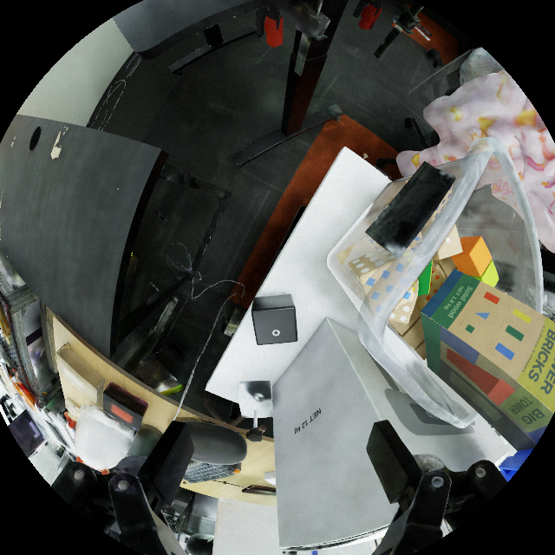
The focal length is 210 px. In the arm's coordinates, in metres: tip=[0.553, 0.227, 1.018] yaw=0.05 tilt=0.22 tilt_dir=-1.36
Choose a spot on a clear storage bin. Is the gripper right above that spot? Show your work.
Clear storage bin: at (407, 237)
Spot straight below the gripper: (270, 236)
Offset right in the picture ≈ 0.117 m
Offset up in the picture ≈ 0.086 m
Picture right, in the arm's axes = (cos(yaw), sin(yaw)) = (cos(0.05), sin(0.05)) = (0.999, 0.050)
Picture up, in the arm's axes = (-sin(yaw), cos(yaw)) = (-0.050, 0.999)
Move = offset right * picture right + offset up * picture up = 0.117 * (0.999, 0.050) + 0.086 * (-0.050, 0.999) = (0.113, 0.092) m
New position = tip + move = (0.553, 0.227) + (0.113, 0.092) = (0.666, 0.319) m
Distance to move = sqrt(0.113^2 + 0.092^2) = 0.146 m
Lined up (within 0.02 m)? 0.146 >= 0.02, so no
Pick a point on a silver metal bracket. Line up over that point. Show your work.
Silver metal bracket: at (258, 397)
Spot straight below the gripper: (270, 236)
Offset right in the picture ≈ -0.034 m
Offset up in the picture ≈ -0.284 m
Picture right, in the arm's axes = (cos(yaw), sin(yaw)) = (cos(0.05), sin(0.05)) = (0.999, 0.050)
Picture up, in the arm's axes = (-sin(yaw), cos(yaw)) = (-0.050, 0.999)
Move = offset right * picture right + offset up * picture up = -0.034 * (0.999, 0.050) + (-0.284) * (-0.050, 0.999) = (-0.020, -0.285) m
New position = tip + move = (0.553, 0.227) + (-0.020, -0.285) = (0.533, -0.058) m
Distance to move = sqrt((-0.020)^2 + (-0.285)^2) = 0.286 m
Lined up already (within 0.02 m)? 0.286 >= 0.02, so no
